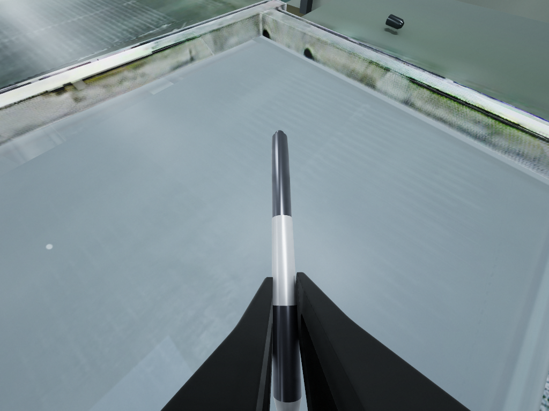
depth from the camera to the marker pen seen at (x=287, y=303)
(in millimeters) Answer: 68 millimetres
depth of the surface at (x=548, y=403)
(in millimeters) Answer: 89 millimetres
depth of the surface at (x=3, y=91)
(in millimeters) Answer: 165 millimetres
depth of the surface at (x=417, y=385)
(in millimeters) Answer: 24 millimetres
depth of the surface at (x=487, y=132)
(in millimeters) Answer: 163 millimetres
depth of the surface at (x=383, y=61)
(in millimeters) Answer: 193 millimetres
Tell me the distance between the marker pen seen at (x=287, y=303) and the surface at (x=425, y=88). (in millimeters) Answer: 236 millimetres
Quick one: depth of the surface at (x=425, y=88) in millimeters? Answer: 174 millimetres
